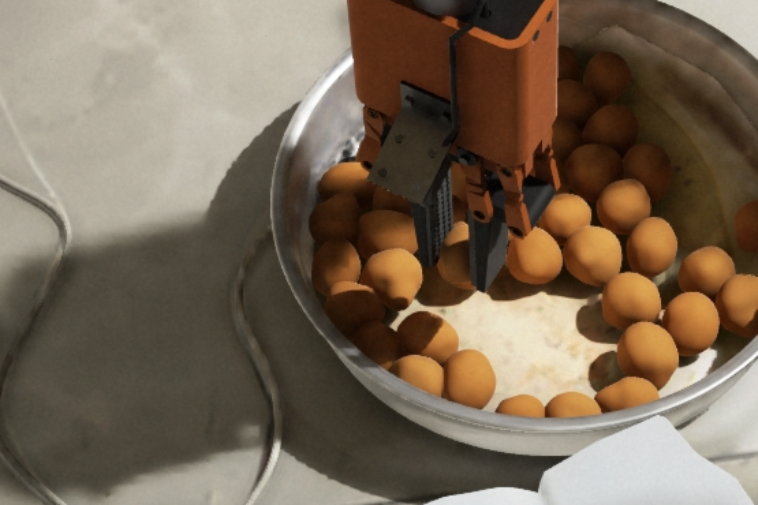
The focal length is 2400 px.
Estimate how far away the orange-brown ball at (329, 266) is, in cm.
117.6
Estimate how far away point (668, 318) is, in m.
1.159
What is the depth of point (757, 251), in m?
1.199
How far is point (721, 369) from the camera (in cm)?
110.9
